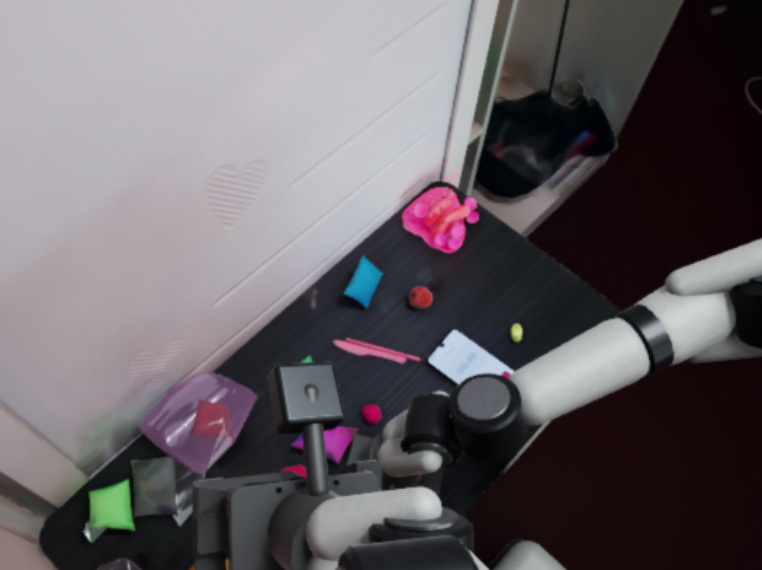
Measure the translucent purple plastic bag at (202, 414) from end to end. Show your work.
Physical span ~ 12.5 cm
Opposite edges: (168, 455), (232, 380)
Apparent span = sqrt((232 - 168)**2 + (455 - 380)**2) = 99 px
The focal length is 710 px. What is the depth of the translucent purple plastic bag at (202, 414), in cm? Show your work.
Distance from the camera = focal length * physical span / apparent span = 710 * 12.5 / 99 = 89.6 cm
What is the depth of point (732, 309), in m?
0.638
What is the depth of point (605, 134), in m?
1.802
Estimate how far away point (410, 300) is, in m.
1.026
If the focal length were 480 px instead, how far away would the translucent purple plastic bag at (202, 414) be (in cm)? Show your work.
Distance from the camera = focal length * physical span / apparent span = 480 * 12.5 / 99 = 60.6 cm
